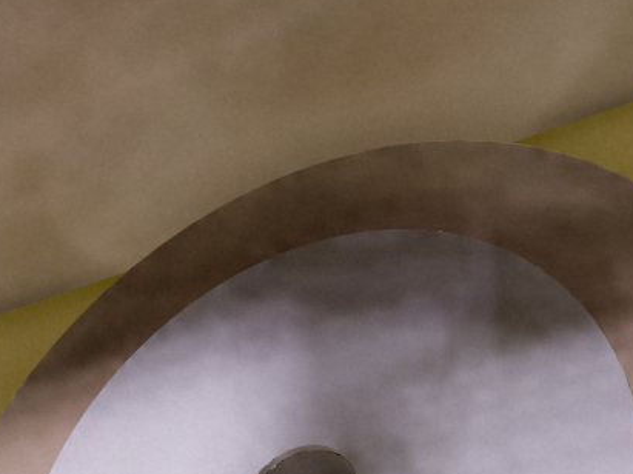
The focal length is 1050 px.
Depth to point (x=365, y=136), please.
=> Approximately 5.2 inches
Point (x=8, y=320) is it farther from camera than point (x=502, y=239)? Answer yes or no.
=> Yes
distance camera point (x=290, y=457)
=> Approximately 3.4 inches
